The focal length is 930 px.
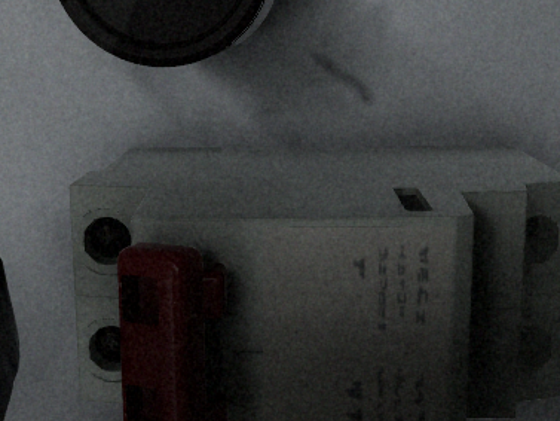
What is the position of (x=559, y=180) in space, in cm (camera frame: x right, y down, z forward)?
(4.0, -0.4, 13.2)

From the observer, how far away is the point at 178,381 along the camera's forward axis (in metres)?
0.105

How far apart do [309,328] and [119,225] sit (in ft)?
0.129

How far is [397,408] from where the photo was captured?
0.113 m

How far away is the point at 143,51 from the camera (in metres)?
0.120

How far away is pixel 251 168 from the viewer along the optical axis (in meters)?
0.146

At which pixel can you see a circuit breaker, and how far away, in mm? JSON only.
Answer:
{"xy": [236, 280], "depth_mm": 111}

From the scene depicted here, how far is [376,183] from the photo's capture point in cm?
13.1

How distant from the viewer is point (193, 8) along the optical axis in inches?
4.72

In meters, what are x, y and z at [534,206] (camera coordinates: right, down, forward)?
(0.036, -0.001, 0.131)

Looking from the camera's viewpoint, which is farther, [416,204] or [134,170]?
[134,170]

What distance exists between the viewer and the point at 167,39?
0.121 metres

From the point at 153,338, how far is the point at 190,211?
0.055 feet

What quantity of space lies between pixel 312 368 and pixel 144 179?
0.042m

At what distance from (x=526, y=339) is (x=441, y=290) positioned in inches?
1.71

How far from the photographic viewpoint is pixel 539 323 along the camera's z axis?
0.135 metres

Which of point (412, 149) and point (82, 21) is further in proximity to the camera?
point (412, 149)

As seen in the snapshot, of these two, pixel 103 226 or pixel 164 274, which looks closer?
pixel 164 274
